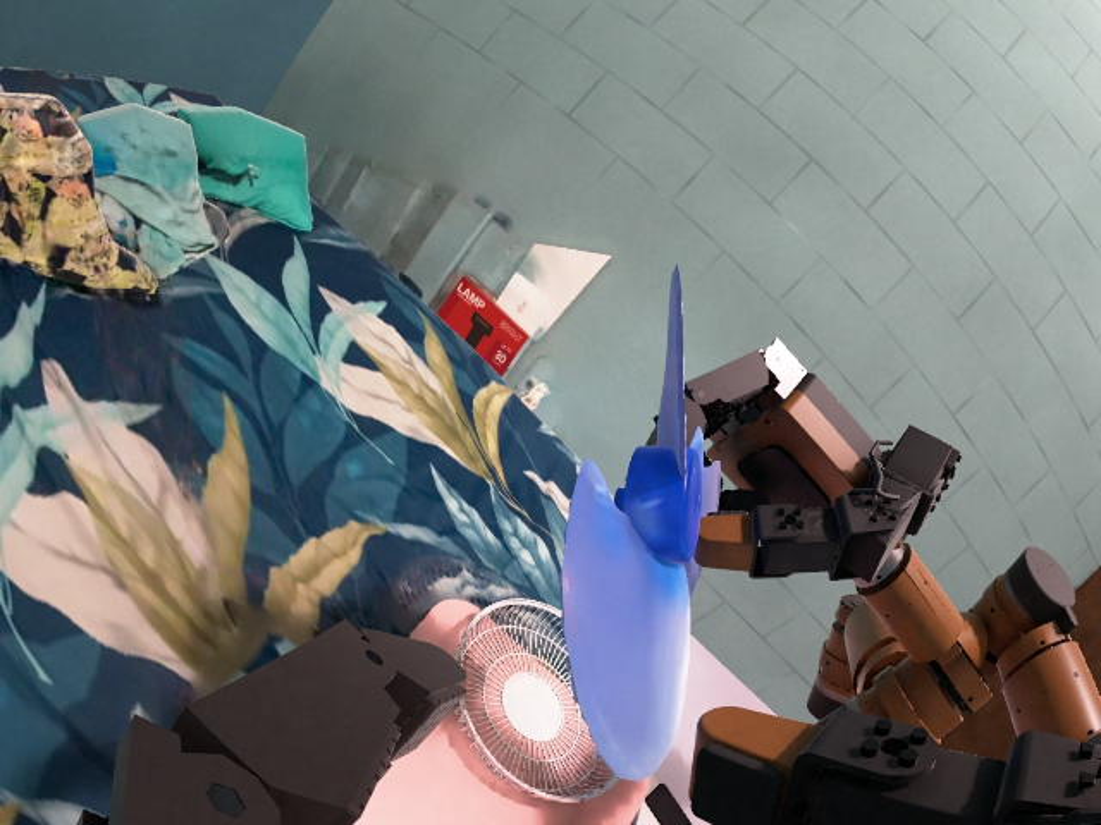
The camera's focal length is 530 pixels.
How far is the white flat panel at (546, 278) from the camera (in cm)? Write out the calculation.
True size ≈ 25.0 cm
Endpoints: (512, 319), (573, 249)
Apparent size = √((573 − 512)² + (319 − 249)²) = 93 px
Depth = focal length × true size / apparent size = 530 × 25.0 / 93 = 142.5 cm
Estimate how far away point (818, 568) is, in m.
0.230
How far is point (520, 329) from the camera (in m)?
1.385
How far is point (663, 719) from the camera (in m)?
0.176
